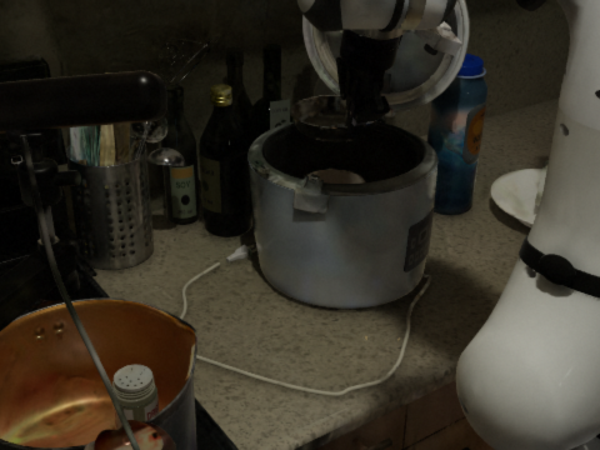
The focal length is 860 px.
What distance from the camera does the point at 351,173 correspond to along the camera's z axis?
53.43 inches

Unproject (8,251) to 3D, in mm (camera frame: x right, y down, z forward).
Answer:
(-426, 39, 1270)

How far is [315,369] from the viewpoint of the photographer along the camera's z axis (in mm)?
1147

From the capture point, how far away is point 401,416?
1.20 m

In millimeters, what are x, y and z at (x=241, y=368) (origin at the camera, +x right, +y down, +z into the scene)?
(-77, 191, 1147)

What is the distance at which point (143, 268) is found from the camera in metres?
1.36

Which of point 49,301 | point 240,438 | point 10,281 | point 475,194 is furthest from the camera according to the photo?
point 475,194

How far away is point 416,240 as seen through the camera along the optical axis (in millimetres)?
1231

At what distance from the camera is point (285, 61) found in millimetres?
1539

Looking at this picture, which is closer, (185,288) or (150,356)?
(150,356)

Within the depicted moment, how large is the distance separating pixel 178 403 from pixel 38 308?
0.21 meters

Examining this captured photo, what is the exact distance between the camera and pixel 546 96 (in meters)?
2.01

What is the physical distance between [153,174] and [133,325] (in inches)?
22.26

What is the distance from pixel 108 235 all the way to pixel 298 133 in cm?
33.1

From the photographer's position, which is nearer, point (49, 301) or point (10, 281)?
point (10, 281)

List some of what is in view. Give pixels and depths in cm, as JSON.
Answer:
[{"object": "rice cooker", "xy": [373, 220], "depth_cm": 116.8}, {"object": "dark bottle", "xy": [220, 208], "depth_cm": 140.8}, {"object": "silver utensil holder", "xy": [141, 241], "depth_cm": 134.9}]

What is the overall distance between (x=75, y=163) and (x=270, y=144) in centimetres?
28.6

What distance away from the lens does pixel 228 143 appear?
1.36 m
